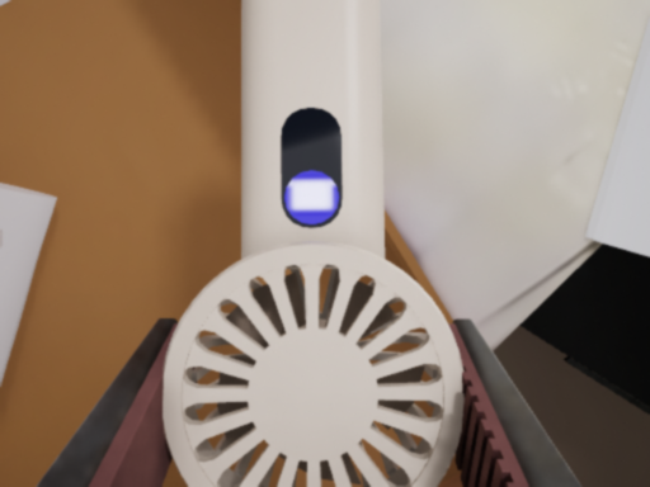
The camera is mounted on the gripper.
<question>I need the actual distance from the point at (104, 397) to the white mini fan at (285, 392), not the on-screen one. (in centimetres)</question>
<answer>About 3 centimetres.</answer>
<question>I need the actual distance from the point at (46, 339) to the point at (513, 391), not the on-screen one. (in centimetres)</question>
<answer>About 22 centimetres.</answer>
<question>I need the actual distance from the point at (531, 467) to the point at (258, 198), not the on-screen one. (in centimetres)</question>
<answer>About 7 centimetres.</answer>
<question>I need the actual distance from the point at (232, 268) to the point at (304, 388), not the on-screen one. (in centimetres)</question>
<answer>About 3 centimetres.</answer>
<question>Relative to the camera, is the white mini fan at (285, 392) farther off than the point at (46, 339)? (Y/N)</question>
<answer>N</answer>
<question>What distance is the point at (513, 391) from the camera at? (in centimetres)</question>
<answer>8 centimetres.</answer>
